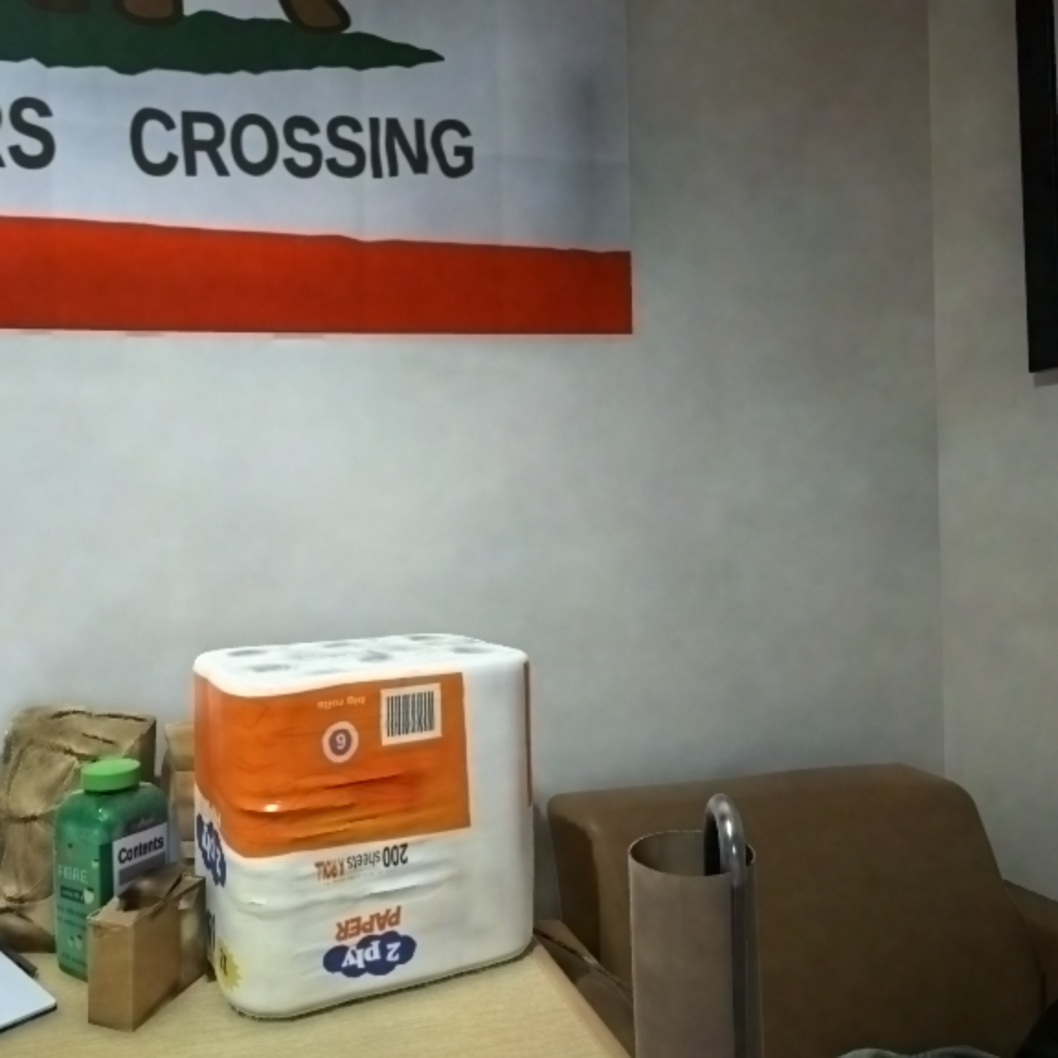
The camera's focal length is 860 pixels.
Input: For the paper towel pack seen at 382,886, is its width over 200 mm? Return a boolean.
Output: true
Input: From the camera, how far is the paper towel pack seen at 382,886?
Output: approximately 764 mm
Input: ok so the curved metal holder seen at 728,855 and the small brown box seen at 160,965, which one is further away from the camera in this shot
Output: the small brown box
